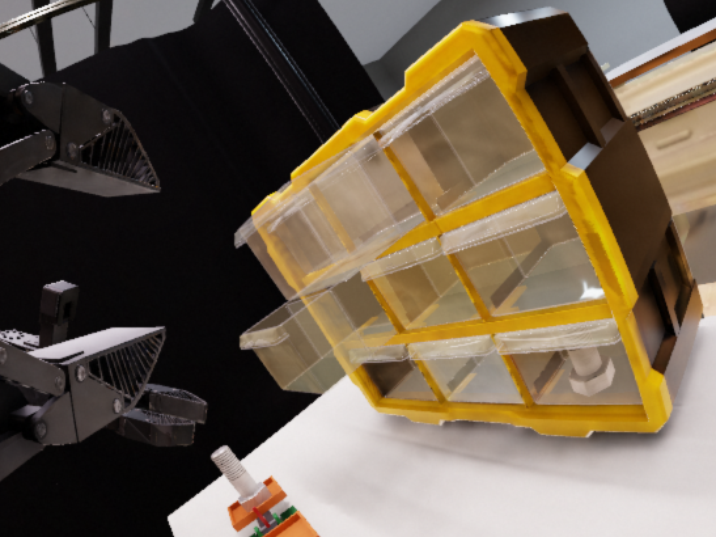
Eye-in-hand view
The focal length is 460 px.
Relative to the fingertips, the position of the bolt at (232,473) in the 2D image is lower.
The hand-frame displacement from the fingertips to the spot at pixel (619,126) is 29 cm right, 11 cm up and 13 cm forward.
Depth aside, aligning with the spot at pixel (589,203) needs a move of 23 cm right and 4 cm up.
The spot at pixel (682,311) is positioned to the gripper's right.
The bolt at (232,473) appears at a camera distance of 49 cm.
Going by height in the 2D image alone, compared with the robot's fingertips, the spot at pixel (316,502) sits lower.
